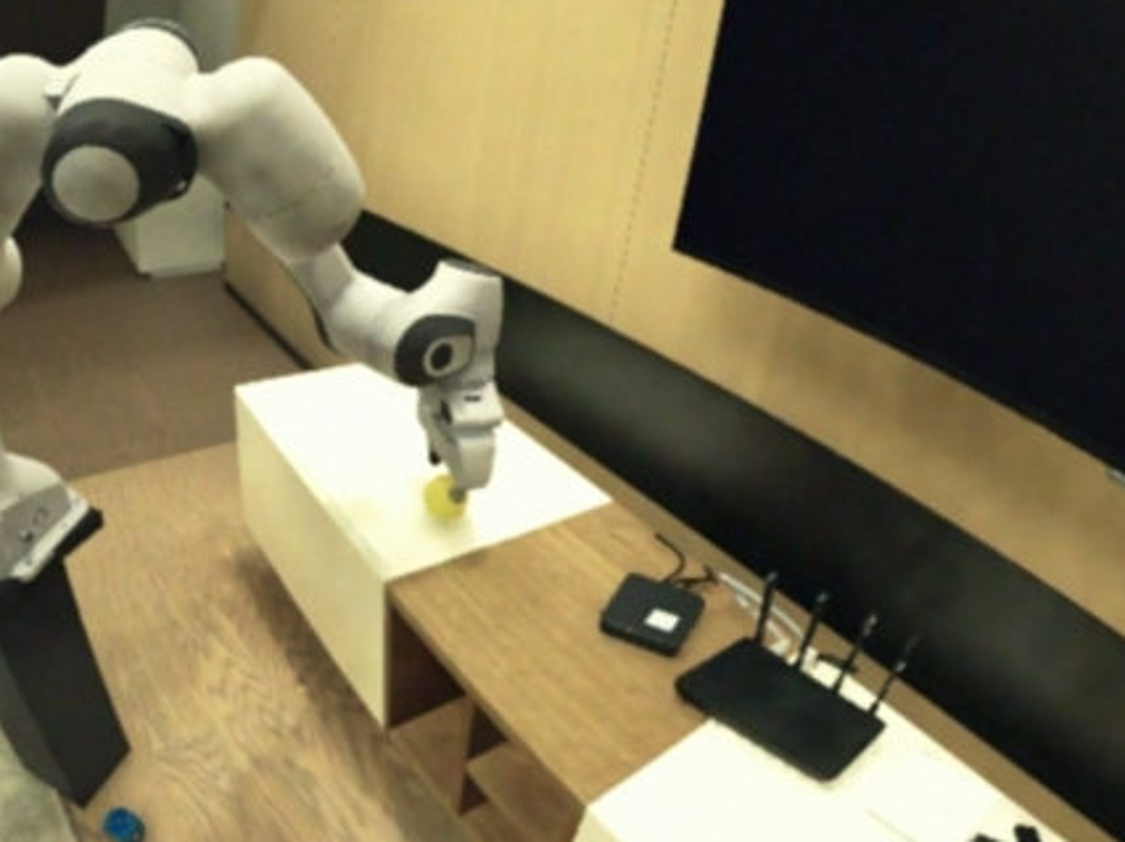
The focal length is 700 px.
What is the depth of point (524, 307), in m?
1.28
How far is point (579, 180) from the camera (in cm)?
110.8
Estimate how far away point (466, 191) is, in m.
1.35
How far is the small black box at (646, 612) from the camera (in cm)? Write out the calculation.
Physical span ≈ 10.5 cm
Opposite edges: (610, 599), (691, 629)
Span in the image = √((691 − 610)² + (629 − 599)²) = 86 px
Distance = focal length × physical span ÷ span in the image = 700 × 10.5 ÷ 86 = 85.5 cm
